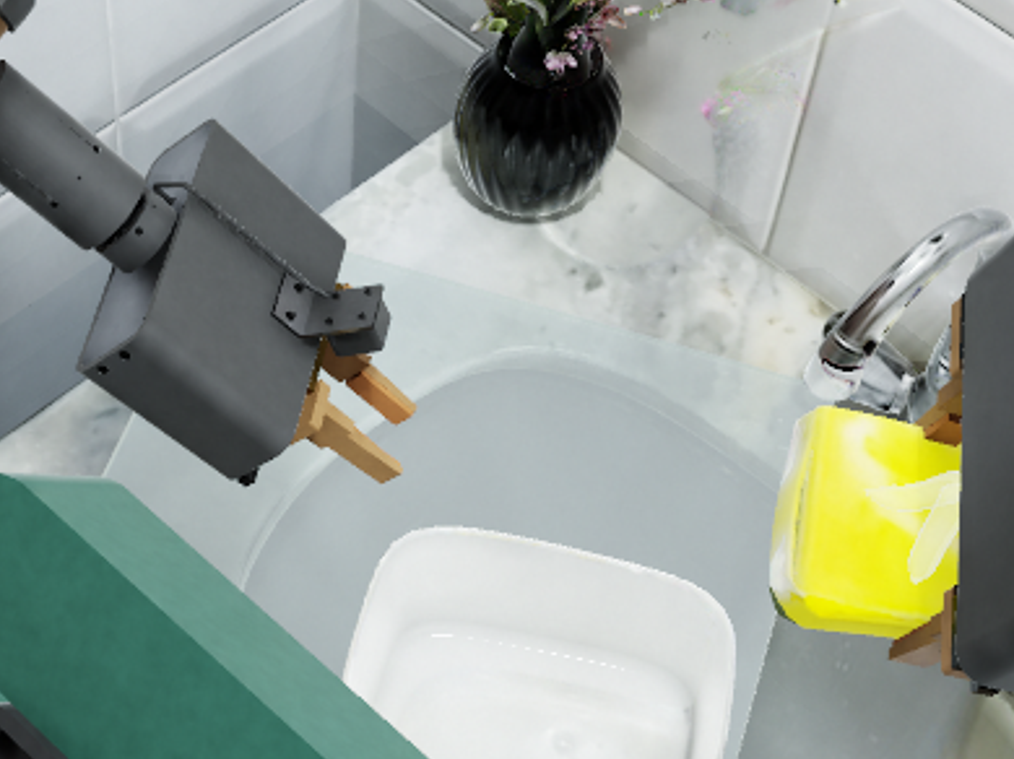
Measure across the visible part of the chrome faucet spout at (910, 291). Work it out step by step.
Physical size: about 12.5 cm
Opposite edges: (810, 389), (995, 208)
Apparent size = sqrt((995 - 810)^2 + (389 - 208)^2) = 259 px
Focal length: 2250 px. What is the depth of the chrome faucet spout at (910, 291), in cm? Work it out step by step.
Distance = focal length * physical size / apparent size = 2250 * 12.5 / 259 = 108.6 cm
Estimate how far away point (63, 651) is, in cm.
50.9
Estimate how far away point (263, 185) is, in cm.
102.4
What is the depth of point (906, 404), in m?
1.281
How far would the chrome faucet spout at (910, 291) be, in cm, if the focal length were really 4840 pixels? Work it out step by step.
Distance = focal length * physical size / apparent size = 4840 * 12.5 / 259 = 233.6 cm
